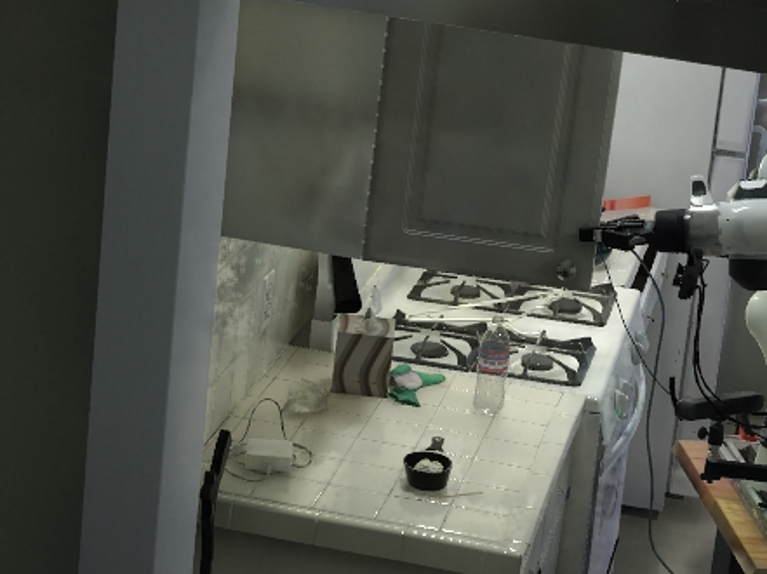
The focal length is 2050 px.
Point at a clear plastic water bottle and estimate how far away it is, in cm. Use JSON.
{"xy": [493, 373], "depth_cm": 398.7}
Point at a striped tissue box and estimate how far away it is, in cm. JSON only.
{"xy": [366, 359], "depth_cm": 400.9}
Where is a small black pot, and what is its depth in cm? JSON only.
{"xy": [416, 479], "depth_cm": 362.6}
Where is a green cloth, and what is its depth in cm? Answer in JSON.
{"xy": [420, 380], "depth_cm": 410.0}
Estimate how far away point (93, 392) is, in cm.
222.3
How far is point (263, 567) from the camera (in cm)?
354.1
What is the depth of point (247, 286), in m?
3.836
